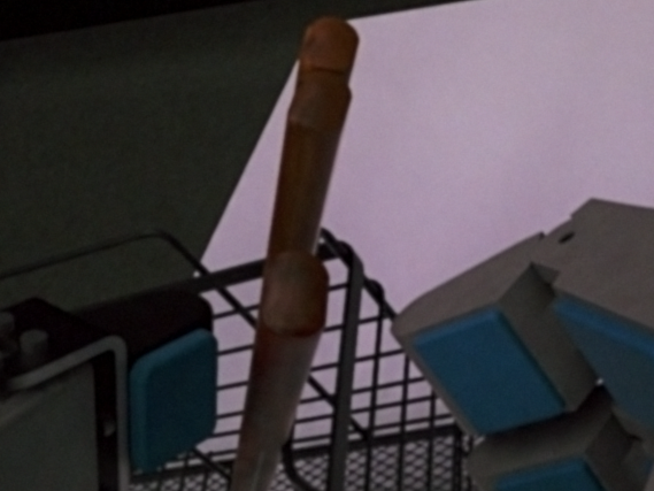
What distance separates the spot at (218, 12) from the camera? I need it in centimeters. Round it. Depth: 209 cm.
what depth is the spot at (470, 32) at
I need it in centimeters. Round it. The camera is 51 cm from the spot at (470, 32).
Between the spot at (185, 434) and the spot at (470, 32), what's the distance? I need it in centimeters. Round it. About 37 cm apart.
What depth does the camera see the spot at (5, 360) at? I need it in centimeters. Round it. Maybe 16 cm.
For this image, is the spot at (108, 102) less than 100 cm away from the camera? no
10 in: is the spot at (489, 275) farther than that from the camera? no
